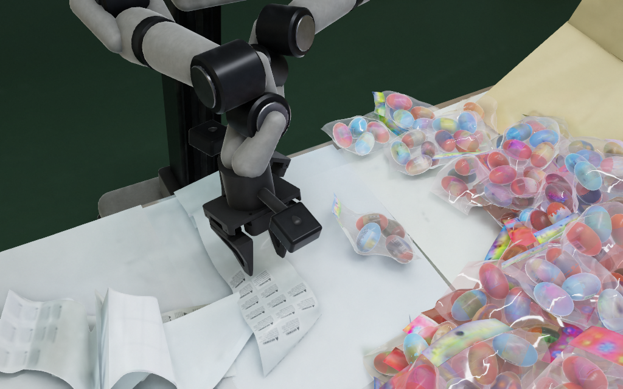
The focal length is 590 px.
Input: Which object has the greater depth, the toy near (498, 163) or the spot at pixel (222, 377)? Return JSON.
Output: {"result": "toy near (498, 163)"}
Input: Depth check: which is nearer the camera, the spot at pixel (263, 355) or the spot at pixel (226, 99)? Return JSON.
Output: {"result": "spot at pixel (226, 99)"}
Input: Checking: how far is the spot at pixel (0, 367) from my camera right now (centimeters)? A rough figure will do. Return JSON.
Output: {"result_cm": 65}
